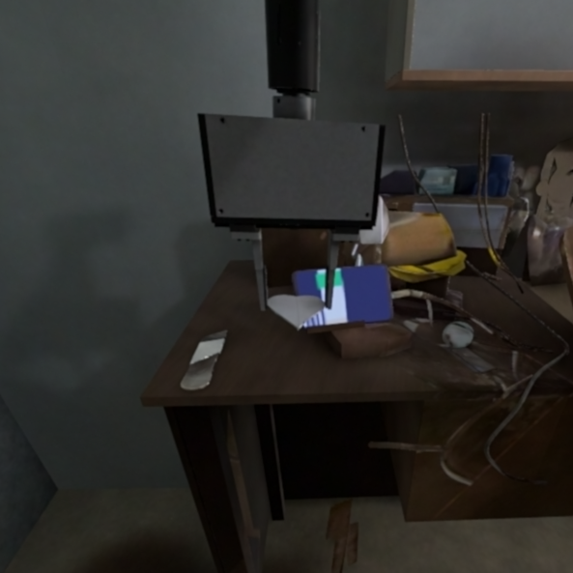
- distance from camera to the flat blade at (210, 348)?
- 20.3 in
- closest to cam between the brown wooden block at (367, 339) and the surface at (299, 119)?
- the surface at (299, 119)
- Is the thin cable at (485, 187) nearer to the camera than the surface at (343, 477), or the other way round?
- the thin cable at (485, 187)
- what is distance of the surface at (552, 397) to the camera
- 15.2 in
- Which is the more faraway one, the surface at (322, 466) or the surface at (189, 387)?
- the surface at (322, 466)
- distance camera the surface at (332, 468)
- 41.9 in
